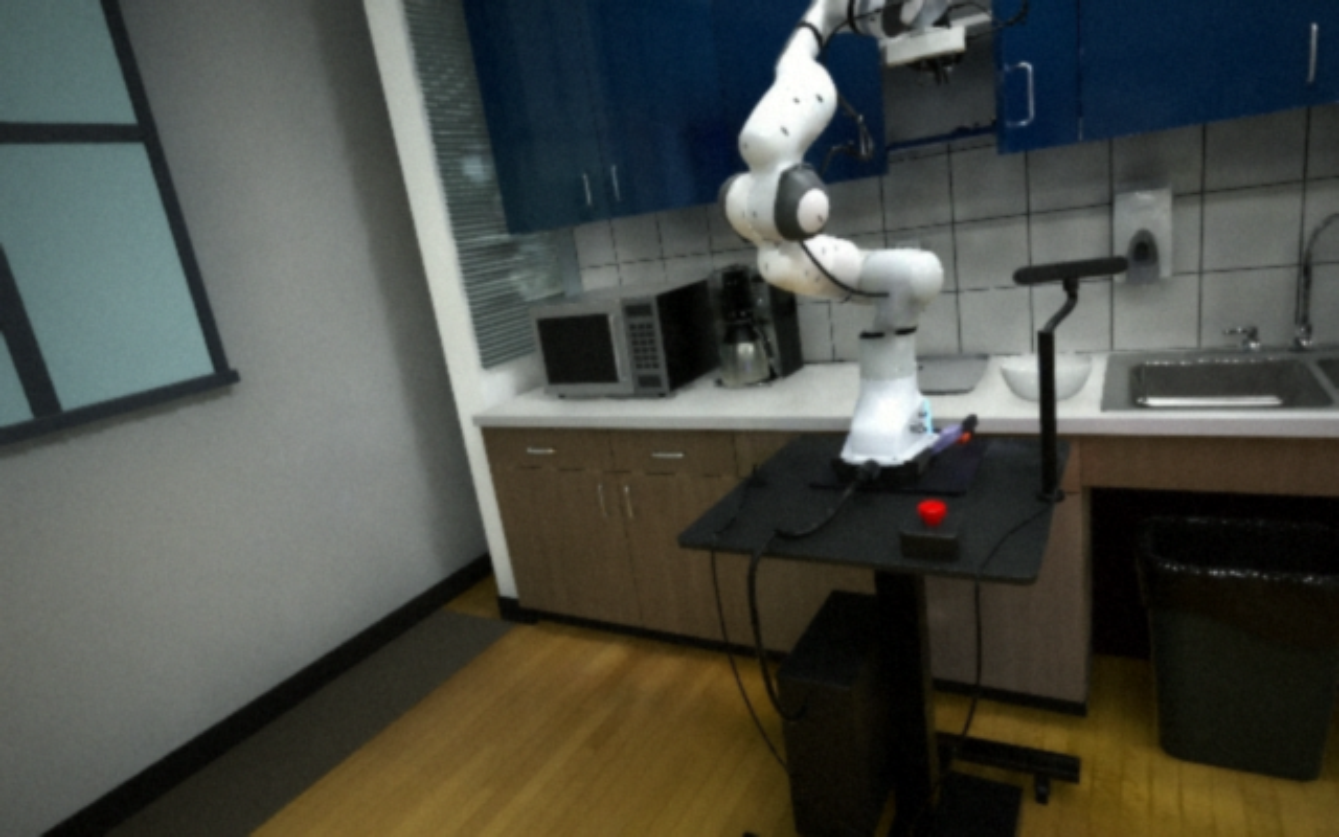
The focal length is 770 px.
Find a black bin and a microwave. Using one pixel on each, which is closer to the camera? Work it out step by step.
Black bin: pixel (1222, 618), depth ~ 164.3 cm
Microwave: pixel (588, 344), depth ~ 250.6 cm
Compare the depths: 164.3 < 250.6
Closer: black bin
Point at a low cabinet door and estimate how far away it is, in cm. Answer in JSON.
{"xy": [578, 511], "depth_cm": 256.2}
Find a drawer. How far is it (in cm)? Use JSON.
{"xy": [545, 446], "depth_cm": 255.0}
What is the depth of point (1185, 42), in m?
1.610
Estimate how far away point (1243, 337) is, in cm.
201.1
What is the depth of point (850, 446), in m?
1.571
